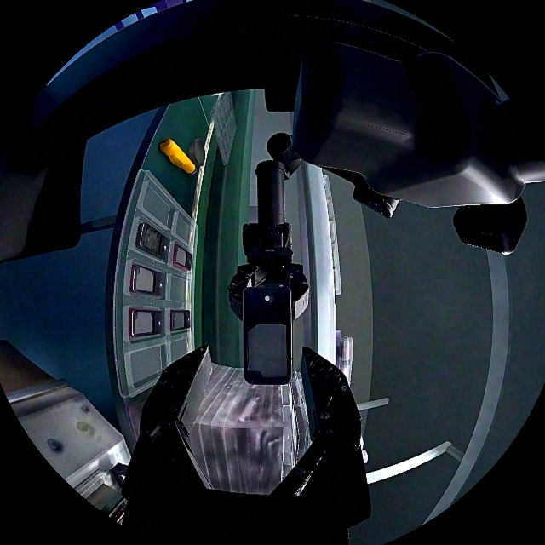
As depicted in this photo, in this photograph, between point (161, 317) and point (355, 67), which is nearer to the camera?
point (355, 67)

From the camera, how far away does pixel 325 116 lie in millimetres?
143

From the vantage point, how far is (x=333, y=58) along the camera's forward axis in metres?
0.109

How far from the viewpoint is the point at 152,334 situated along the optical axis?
0.357 metres

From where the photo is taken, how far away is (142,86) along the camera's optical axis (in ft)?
0.568

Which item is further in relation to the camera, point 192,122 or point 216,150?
point 216,150

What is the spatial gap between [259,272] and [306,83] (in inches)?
10.27

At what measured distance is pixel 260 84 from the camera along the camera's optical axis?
232mm

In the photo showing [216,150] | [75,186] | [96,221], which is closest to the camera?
[75,186]

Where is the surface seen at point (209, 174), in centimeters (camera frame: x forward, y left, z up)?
(82.5, 29.2, 45.2)

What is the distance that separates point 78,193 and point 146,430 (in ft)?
2.796

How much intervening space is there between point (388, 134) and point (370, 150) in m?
0.039

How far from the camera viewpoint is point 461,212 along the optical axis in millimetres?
251

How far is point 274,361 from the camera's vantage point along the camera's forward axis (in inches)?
8.01

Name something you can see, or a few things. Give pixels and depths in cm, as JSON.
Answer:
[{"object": "phone housing", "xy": [264, 365], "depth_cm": 20.3}, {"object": "stacked tray", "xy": [265, 488], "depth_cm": 21.4}]

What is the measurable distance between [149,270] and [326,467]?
0.419m

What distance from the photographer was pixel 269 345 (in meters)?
0.208

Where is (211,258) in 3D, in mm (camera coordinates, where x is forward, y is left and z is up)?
(914, 284, 65)
